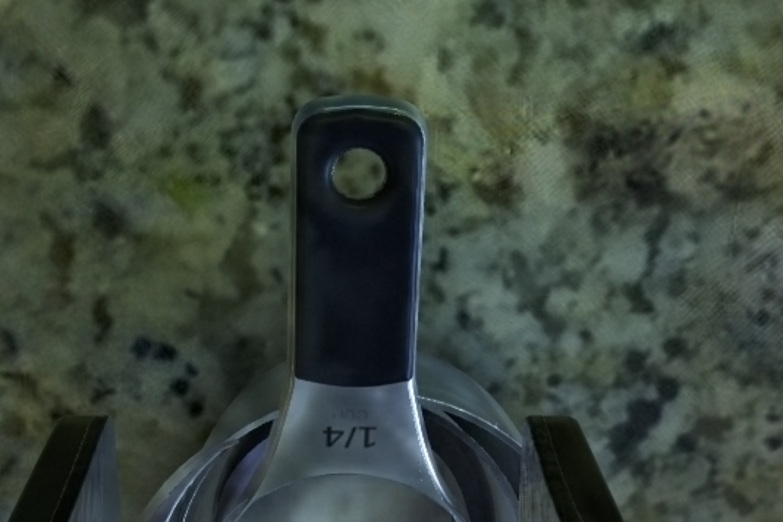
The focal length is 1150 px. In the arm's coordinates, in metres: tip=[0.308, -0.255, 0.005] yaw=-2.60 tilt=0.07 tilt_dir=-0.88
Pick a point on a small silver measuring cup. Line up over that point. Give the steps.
Small silver measuring cup: pixel (354, 301)
Going straight down, the gripper lands at: (325, 337)
Gap right in the image ≈ 0.005 m
Gap up in the image ≈ 0.006 m
Image right, in the arm's axes = (cos(yaw), sin(yaw)) = (cos(-2.60), sin(-2.60)) = (-0.857, -0.516)
Image up, in the arm's axes = (-sin(yaw), cos(yaw)) = (0.516, -0.857)
Move = gap right × image right + gap up × image up = 0.005 × (-0.857, -0.516) + 0.006 × (0.516, -0.857) = (-0.001, -0.008) m
New position = tip + move = (0.308, -0.255) + (-0.001, -0.008) = (0.307, -0.263) m
Length of the move = √((-0.001)² + (-0.008)²) = 0.008 m
Already lined up (within 0.02 m)? 0.008 < 0.02, so yes
